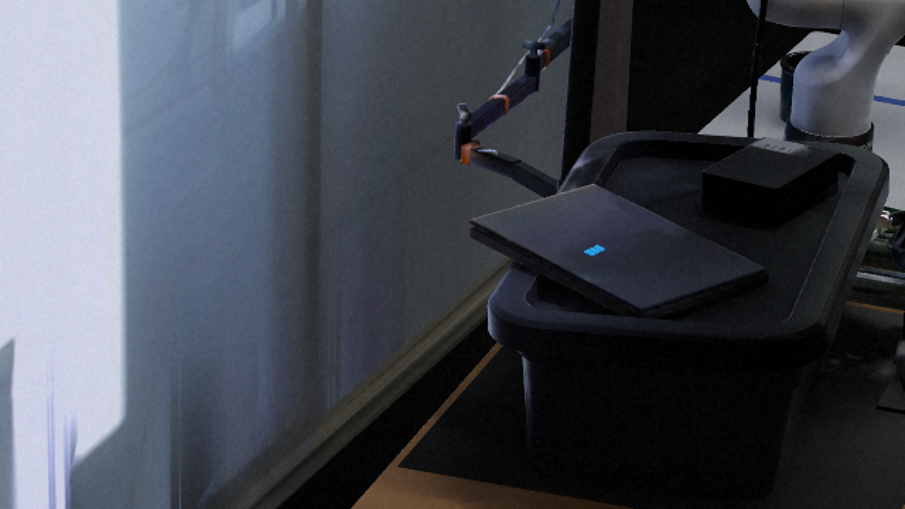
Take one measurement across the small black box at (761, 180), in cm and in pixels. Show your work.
Physical span ~ 16.9 cm
Edges: (705, 168), (831, 195)
Span in the image = sqrt((831 - 705)**2 + (195 - 168)**2) = 129 px
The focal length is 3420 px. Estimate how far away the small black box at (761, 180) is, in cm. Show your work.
Depth = focal length * physical span / span in the image = 3420 * 16.9 / 129 = 448.0 cm
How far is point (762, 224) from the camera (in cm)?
424.5
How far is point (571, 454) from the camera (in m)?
4.037
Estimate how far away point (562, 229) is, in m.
4.141
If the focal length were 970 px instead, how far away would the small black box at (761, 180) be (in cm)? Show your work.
Depth = focal length * physical span / span in the image = 970 * 16.9 / 129 = 127.1 cm
